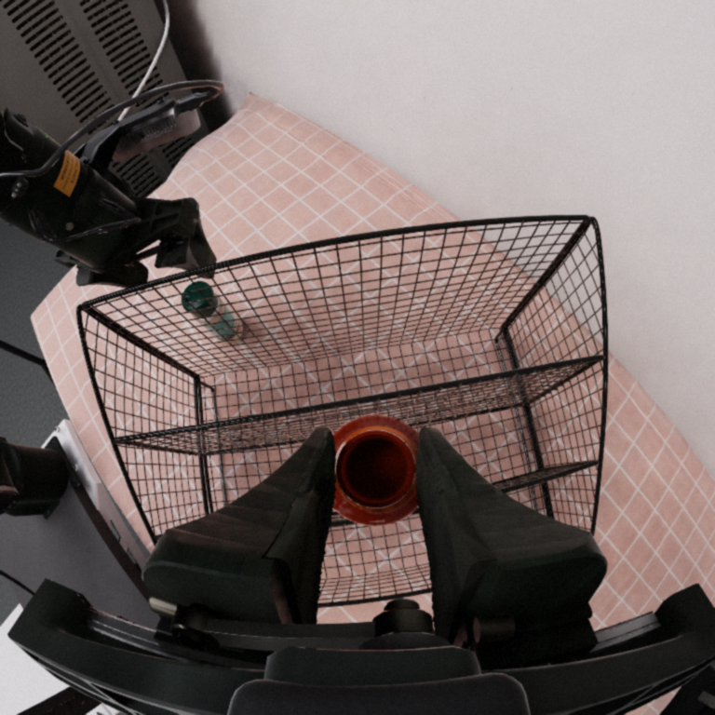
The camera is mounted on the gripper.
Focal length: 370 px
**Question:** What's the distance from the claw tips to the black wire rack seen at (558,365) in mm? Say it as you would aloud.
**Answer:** One hundred fifty-nine millimetres

